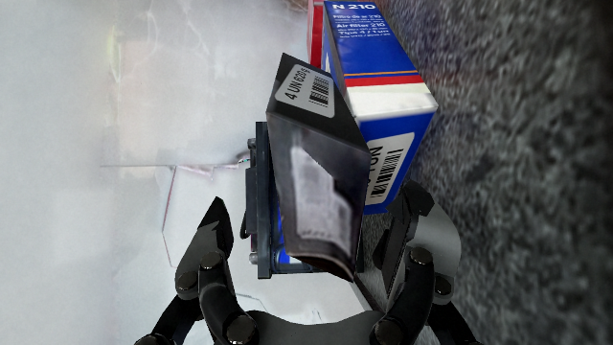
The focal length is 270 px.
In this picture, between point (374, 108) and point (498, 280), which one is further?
point (374, 108)

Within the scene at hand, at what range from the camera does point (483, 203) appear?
0.130 metres

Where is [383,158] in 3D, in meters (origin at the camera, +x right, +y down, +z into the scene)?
(0.056, -0.010, 0.195)

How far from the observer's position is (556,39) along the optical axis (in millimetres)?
91

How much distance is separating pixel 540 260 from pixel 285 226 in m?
0.121

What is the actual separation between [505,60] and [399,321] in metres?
0.113

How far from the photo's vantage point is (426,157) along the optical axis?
0.611 feet

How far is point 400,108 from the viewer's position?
0.532 ft

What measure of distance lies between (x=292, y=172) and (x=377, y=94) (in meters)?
0.078

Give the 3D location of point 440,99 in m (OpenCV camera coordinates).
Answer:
(0.083, -0.046, 0.167)

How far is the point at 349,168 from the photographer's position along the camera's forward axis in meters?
0.128

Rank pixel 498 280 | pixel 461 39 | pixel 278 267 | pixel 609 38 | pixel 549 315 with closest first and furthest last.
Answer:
pixel 609 38 < pixel 549 315 < pixel 498 280 < pixel 461 39 < pixel 278 267

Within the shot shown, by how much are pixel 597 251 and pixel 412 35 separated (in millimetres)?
178

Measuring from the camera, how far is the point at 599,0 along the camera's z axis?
0.078 metres

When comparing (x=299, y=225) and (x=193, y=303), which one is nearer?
(x=193, y=303)

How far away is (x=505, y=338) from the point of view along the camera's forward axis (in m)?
0.118

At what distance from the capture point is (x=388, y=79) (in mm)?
183
